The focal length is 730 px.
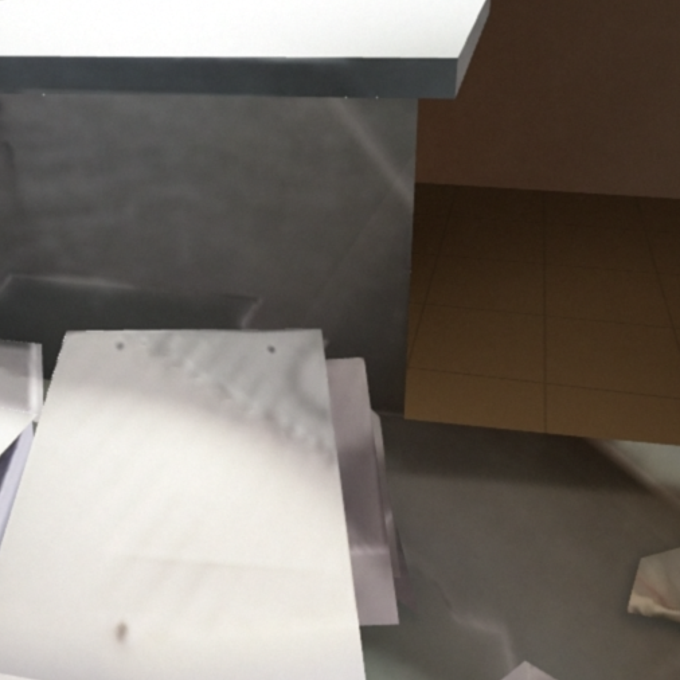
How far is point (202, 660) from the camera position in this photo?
0.249m

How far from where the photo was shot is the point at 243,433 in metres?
0.328

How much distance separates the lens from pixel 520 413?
5.707 ft

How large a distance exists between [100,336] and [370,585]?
0.173m

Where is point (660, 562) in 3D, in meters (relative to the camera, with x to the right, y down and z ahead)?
(0.179, 0.124, 0.407)

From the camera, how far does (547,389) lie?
1822 millimetres

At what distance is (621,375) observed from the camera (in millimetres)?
1868

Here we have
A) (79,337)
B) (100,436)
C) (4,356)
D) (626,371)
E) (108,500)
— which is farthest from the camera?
(626,371)

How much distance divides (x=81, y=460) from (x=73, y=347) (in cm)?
6.3

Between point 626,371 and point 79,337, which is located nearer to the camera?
point 79,337

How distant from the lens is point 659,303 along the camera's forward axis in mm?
2187

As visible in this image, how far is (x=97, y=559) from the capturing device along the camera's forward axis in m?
0.269

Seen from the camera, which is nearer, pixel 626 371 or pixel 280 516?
pixel 280 516

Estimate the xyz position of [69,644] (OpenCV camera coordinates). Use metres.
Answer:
(-0.093, 0.104, 0.246)

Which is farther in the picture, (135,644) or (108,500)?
(108,500)

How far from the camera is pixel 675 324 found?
2080 millimetres

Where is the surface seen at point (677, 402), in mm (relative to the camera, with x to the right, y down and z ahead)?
(814, 151, 1768)

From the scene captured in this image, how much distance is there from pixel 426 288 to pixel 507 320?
0.295 m

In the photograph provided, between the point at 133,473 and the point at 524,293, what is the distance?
206.6 cm

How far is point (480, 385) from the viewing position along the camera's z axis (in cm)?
184.0

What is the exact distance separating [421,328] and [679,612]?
5.614ft

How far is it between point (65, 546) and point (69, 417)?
6.1 cm

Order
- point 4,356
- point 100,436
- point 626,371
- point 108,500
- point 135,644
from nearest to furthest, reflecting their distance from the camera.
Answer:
point 135,644 < point 108,500 < point 100,436 < point 4,356 < point 626,371
